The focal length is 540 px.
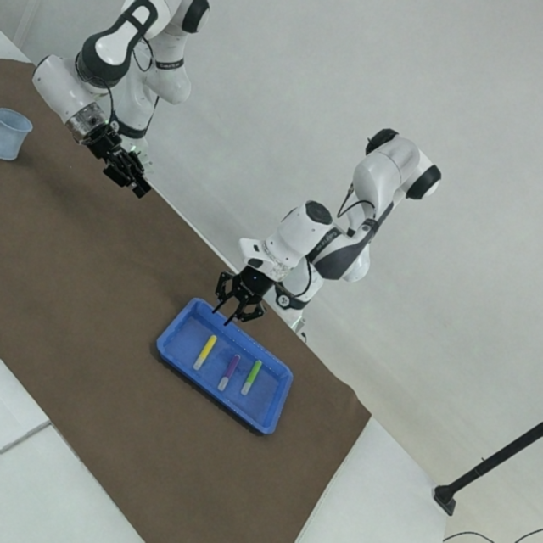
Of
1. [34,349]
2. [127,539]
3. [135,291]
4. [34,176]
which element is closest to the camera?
[127,539]

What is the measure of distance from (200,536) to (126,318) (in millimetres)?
495

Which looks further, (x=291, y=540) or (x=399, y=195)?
(x=399, y=195)

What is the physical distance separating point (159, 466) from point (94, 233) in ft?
2.092

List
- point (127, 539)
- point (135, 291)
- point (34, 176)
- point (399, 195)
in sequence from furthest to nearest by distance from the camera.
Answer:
point (399, 195)
point (34, 176)
point (135, 291)
point (127, 539)

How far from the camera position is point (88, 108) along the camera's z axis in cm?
119.8

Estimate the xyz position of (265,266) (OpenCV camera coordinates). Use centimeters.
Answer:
(-1.3, -1.0, 114.0)

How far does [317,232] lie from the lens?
1.103 m

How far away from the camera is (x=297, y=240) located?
1108mm

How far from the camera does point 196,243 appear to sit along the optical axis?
163.7 cm

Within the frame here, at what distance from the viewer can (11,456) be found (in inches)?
33.63

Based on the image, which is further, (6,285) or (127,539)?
(6,285)

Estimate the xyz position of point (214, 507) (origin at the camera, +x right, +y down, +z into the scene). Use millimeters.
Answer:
(-107, 443, 1008)

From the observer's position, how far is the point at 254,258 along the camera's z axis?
112.2 centimetres

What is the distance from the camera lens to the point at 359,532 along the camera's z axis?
1193 millimetres

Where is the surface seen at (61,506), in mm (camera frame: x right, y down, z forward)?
(-331, 369, 847)

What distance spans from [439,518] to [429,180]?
873 mm

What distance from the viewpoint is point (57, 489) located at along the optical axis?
862 millimetres

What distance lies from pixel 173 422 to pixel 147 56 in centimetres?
119.6

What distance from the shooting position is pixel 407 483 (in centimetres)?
141.6

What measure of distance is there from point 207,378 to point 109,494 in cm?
37.4

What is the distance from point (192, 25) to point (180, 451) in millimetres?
1102

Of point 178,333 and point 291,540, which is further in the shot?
point 178,333
